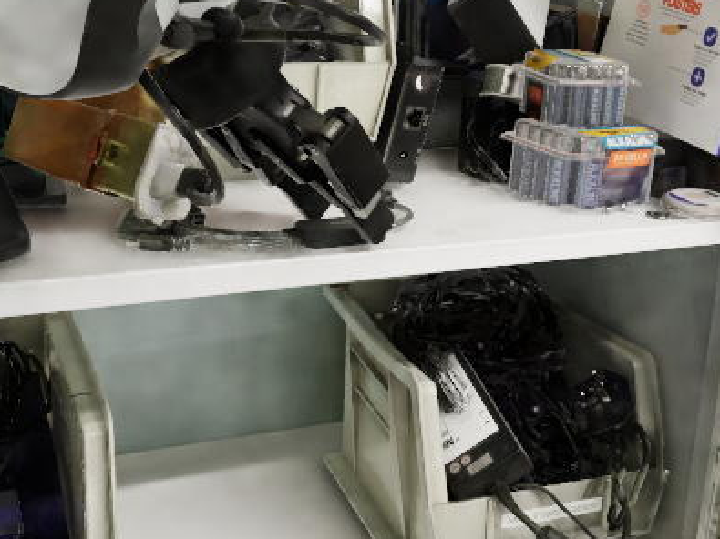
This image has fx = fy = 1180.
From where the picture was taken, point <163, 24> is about 42.8cm away.
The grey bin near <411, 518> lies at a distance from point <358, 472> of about 13.7cm.
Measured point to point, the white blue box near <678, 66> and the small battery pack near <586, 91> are 7.4cm apart.
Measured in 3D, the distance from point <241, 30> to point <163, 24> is 10.8cm.
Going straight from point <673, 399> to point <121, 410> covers 50.1cm.
